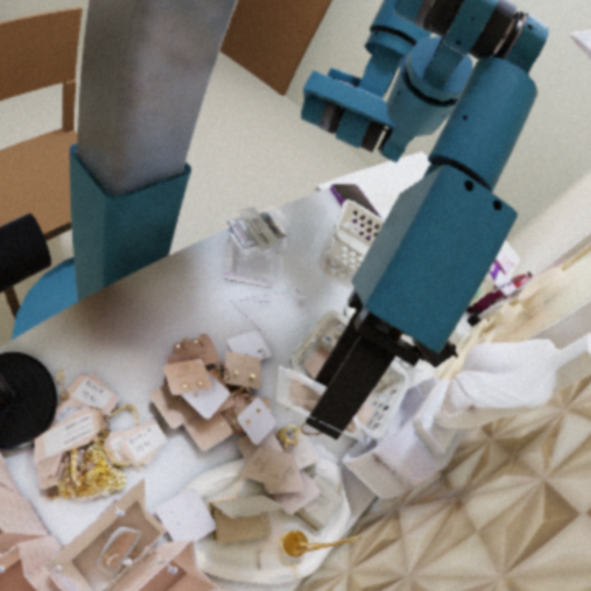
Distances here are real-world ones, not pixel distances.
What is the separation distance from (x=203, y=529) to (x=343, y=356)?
253mm

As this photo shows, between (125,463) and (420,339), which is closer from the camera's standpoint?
(420,339)

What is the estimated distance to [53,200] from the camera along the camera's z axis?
867 mm

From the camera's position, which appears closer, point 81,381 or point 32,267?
point 32,267

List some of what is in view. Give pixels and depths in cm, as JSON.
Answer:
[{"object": "black stand", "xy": [12, 384], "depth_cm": 35.1}, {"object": "white bust", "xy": [549, 369], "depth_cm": 30.8}, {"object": "pink paper gift bag", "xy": [97, 537], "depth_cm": 31.8}]

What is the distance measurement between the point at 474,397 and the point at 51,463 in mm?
432

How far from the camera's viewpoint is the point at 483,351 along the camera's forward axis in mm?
392

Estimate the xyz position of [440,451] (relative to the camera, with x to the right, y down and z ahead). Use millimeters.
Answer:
(169, 172, 402)

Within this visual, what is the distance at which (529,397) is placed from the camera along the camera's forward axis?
29.6 centimetres

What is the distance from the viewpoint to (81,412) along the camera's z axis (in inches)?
14.38

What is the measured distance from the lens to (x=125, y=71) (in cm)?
33.5

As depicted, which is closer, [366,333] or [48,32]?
[366,333]

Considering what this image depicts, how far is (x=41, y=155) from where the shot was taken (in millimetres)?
930

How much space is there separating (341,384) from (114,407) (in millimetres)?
300

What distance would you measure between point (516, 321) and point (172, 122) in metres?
0.54

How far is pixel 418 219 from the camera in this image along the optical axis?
7.12 inches

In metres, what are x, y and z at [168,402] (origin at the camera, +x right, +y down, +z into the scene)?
(-0.146, 0.122, 0.423)

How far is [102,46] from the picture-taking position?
0.34 meters
